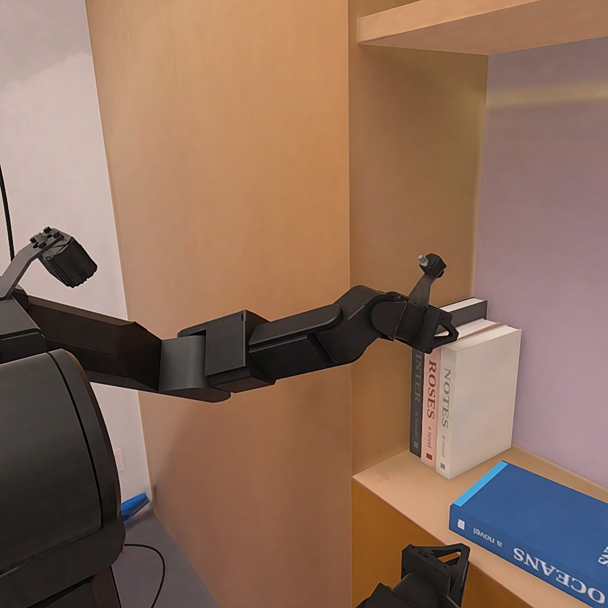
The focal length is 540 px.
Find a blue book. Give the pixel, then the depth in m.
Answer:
(534,529), 0.736 m

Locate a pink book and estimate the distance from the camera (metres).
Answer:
[428,392], 0.919 metres

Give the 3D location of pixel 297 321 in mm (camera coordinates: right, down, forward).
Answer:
(-9, 25, 761)

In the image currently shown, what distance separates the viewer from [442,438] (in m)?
0.911

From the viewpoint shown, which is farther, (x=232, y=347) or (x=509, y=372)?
(x=509, y=372)

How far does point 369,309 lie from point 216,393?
0.289 m

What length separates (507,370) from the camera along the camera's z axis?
94.0cm

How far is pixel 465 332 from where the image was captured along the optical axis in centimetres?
92.9

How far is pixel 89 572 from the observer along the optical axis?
1.083 ft

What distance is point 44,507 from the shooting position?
0.970 feet

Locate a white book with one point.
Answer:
[490, 380]

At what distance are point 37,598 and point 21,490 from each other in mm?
76

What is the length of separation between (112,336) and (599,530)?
0.711 metres

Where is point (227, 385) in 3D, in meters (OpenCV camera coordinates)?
(-0.115, 0.122, 0.814)

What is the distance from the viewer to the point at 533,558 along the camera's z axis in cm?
70.7

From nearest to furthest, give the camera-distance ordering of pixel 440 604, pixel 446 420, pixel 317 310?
1. pixel 440 604
2. pixel 317 310
3. pixel 446 420

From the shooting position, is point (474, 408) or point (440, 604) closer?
point (440, 604)

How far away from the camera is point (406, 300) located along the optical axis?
2.547 feet

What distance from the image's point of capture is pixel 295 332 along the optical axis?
0.745m

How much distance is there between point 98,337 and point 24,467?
454 mm
